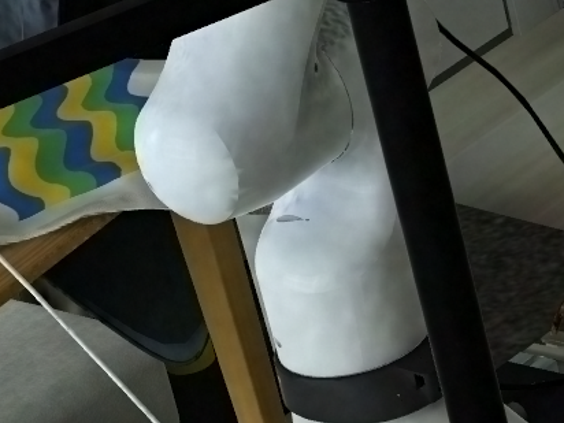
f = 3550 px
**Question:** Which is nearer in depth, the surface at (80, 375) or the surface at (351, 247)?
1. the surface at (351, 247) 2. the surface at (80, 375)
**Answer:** 1

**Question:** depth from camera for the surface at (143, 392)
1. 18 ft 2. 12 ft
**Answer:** 2

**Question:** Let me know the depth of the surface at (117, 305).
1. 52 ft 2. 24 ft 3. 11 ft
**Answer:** 3

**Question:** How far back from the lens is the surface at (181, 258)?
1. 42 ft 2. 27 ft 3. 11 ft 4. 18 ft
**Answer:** 3

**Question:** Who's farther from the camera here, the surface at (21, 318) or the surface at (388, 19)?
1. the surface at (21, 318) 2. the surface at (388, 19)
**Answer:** 1

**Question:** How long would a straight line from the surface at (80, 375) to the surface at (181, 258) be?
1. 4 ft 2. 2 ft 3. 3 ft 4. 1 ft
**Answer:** 4

